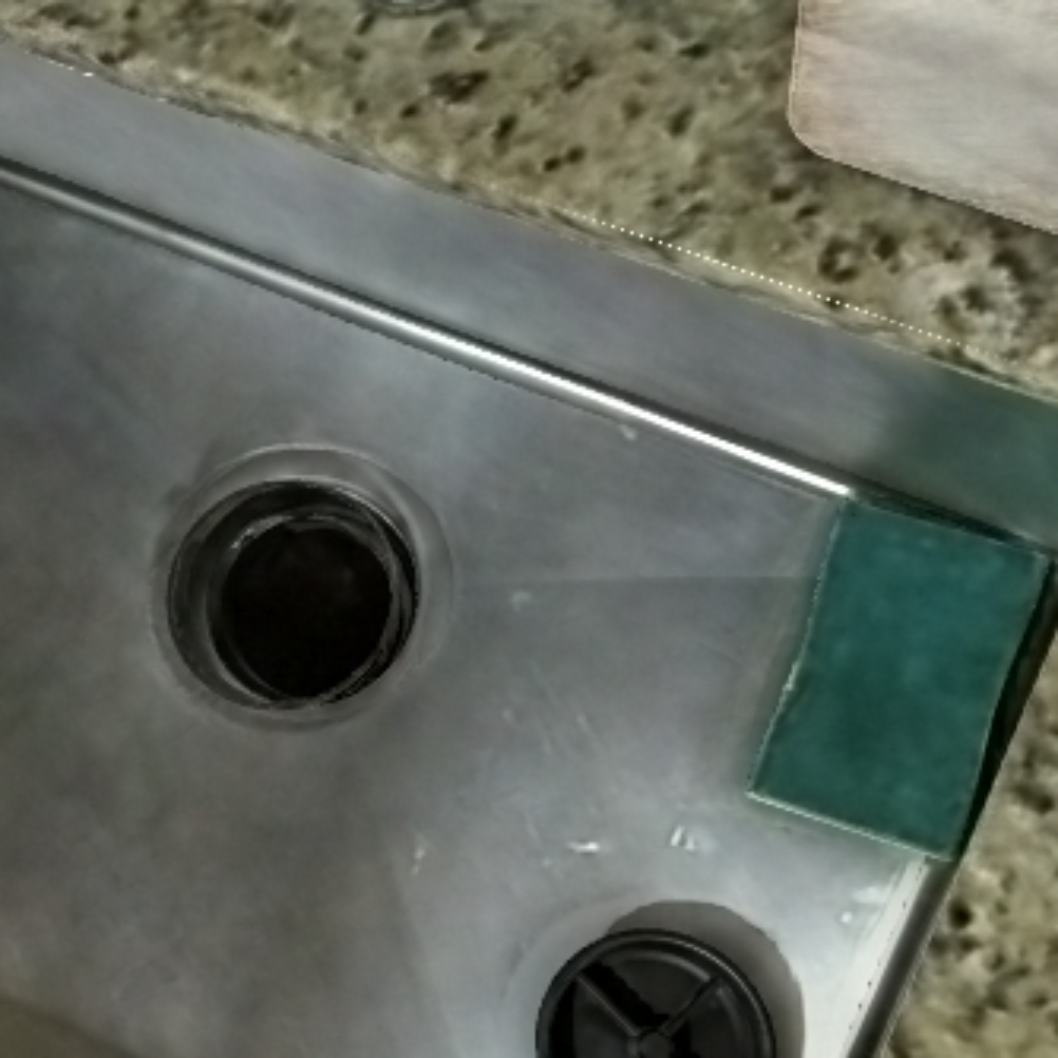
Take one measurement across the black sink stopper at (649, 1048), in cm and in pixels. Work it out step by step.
True size ≈ 8.1 cm
Edges: (536, 1048), (776, 1048)
Apparent size = 776 − 536 = 240 px
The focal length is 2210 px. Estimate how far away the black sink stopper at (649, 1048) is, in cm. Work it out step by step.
Distance = focal length × true size ÷ apparent size = 2210 × 8.1 ÷ 240 = 74.6 cm
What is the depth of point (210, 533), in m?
0.877
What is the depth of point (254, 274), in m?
0.883
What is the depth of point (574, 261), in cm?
73.6
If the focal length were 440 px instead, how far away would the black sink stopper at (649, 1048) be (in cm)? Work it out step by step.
Distance = focal length × true size ÷ apparent size = 440 × 8.1 ÷ 240 = 14.8 cm
